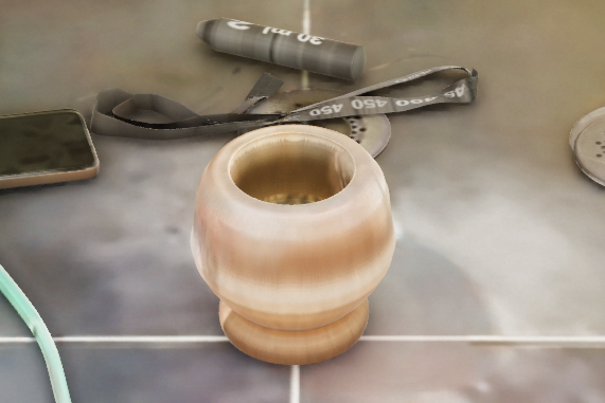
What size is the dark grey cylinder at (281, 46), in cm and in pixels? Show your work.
Physical size ≈ 12.4 cm
Edges: (196, 27), (365, 65)
Apparent size = √((365 − 196)² + (65 − 27)²) = 173 px
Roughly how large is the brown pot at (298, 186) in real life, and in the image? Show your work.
Physical size ≈ 13.8 cm
Edges: (275, 126), (311, 362)
Apparent size = √((311 − 275)² + (362 − 126)²) = 239 px
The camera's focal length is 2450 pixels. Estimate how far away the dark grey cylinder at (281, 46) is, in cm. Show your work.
Depth = focal length × physical size ÷ apparent size = 2450 × 12.4 ÷ 173 = 175.6 cm
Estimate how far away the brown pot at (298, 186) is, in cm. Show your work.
Depth = focal length × physical size ÷ apparent size = 2450 × 13.8 ÷ 239 = 141.5 cm
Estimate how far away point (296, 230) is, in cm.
135.5
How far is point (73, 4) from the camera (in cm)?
176.4
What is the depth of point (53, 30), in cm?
173.5
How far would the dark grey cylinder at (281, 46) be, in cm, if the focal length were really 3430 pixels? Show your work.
Depth = focal length × physical size ÷ apparent size = 3430 × 12.4 ÷ 173 = 245.8 cm
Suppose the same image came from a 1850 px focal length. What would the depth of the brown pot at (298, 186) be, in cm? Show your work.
Depth = focal length × physical size ÷ apparent size = 1850 × 13.8 ÷ 239 = 106.8 cm
